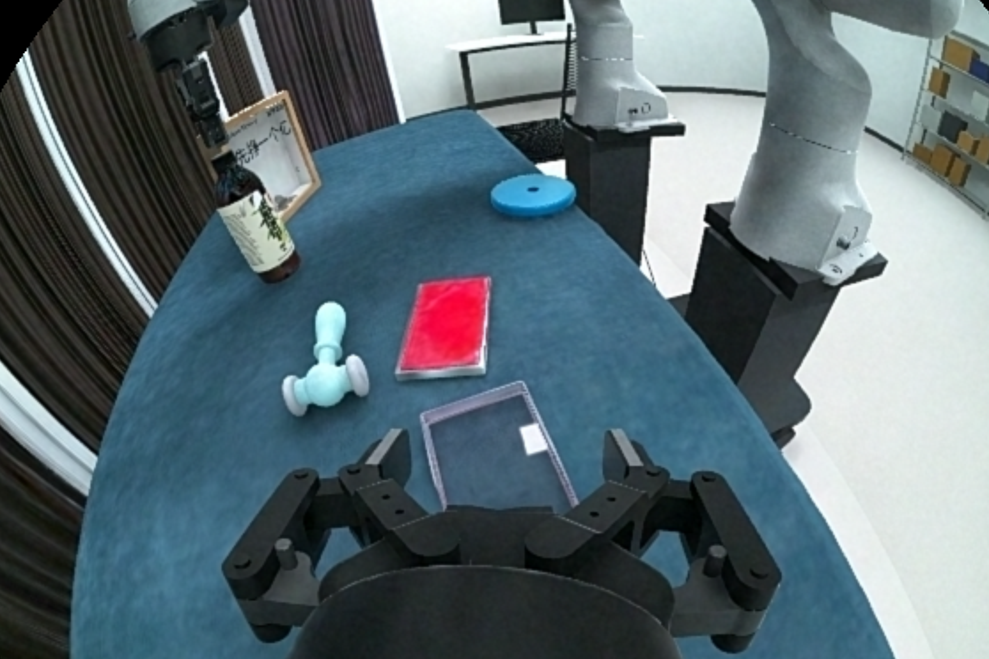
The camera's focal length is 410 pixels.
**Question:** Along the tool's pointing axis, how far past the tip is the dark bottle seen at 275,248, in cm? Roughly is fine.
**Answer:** ~30 cm

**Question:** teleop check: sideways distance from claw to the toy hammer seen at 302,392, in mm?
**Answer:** 175 mm left

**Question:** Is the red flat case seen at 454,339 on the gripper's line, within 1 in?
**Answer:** nope

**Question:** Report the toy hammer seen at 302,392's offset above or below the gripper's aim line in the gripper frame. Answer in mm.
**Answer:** 16 mm down

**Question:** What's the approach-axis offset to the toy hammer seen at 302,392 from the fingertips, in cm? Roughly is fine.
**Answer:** ~13 cm

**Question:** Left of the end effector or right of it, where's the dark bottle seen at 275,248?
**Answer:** left

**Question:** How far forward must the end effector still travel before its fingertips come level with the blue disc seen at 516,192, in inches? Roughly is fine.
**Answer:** ~15 in

